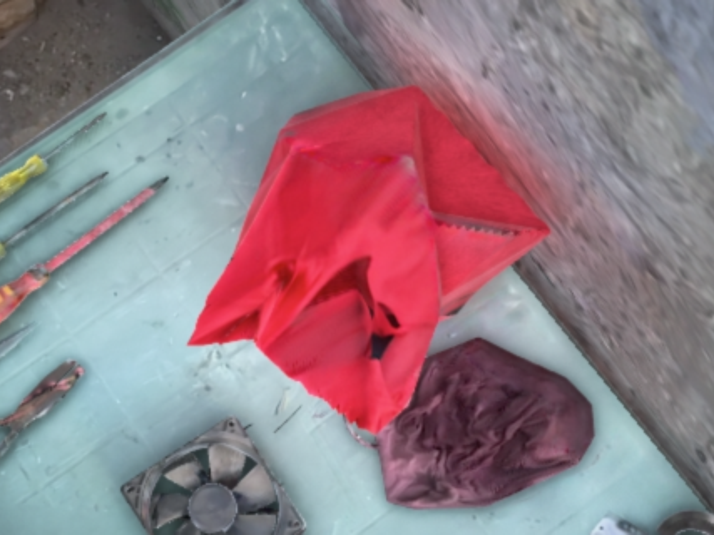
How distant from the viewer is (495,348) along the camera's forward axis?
1.61 m

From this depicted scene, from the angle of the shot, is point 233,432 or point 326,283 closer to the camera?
point 326,283

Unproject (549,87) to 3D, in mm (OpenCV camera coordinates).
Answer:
(143, -133, 1313)

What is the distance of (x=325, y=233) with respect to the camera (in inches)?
55.46

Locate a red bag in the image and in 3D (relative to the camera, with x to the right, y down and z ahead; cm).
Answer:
[340,246], at (-1.3, -1.7, 139.8)

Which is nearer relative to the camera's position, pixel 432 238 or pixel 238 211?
pixel 432 238

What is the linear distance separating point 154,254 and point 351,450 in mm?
258

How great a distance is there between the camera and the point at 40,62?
7.993 feet

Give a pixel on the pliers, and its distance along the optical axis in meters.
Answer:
(24, 413), 1.586 meters

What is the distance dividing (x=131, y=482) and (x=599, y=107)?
21.94 inches

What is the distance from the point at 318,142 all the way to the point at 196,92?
0.842 ft

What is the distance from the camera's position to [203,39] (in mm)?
1689

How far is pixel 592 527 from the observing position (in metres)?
1.58

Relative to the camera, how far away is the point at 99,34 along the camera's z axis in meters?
2.45

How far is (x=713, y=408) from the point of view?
4.794 feet

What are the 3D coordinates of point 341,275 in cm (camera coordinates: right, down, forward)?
(-1.2, 0.6, 139.4)

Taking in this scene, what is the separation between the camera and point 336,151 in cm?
145.2

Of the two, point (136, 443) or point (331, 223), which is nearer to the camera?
point (331, 223)

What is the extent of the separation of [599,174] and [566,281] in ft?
0.91

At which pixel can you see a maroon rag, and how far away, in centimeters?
(510, 415), 157.1 centimeters

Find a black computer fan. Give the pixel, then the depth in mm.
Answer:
(224, 447), 1567 mm
